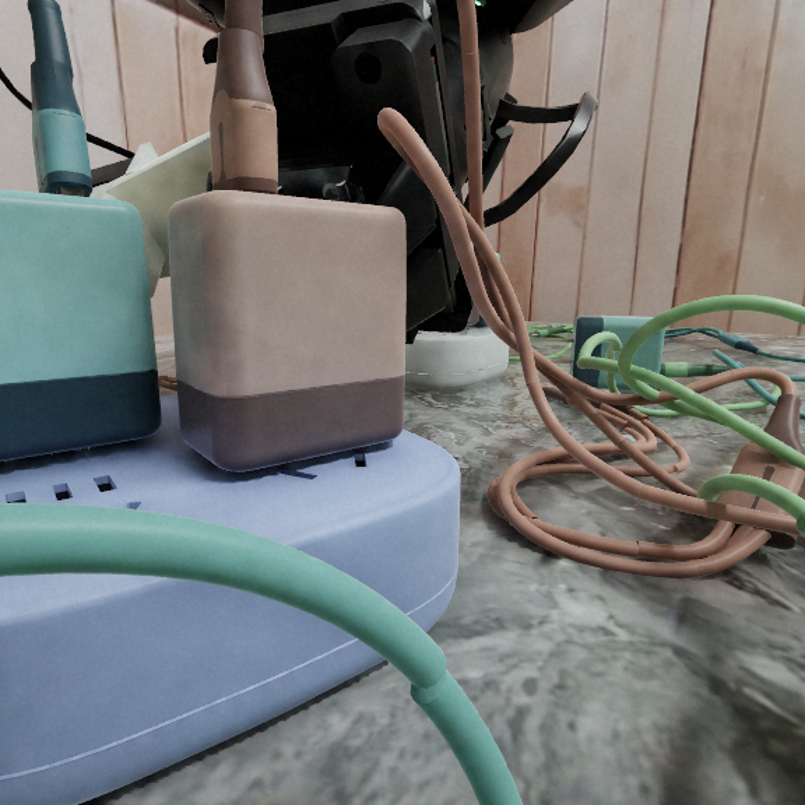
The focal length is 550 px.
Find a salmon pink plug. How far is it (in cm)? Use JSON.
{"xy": [294, 301], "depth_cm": 9.2}
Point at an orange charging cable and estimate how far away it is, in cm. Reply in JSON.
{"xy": [769, 526], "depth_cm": 11.1}
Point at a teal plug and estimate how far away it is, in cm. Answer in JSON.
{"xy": [35, 299], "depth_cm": 9.5}
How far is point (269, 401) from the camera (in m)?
0.093
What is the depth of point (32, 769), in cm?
6.2
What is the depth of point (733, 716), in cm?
8.4
